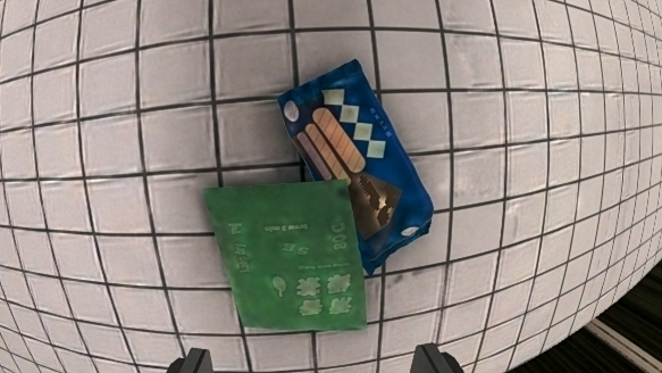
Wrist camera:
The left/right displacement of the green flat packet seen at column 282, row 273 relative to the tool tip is 0.6 inches left.
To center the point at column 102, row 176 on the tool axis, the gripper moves 5.0 inches left and 2.7 inches up.
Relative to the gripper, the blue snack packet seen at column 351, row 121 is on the right.
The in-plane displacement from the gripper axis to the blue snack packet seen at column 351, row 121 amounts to 0.8 inches right and 4.0 inches up.
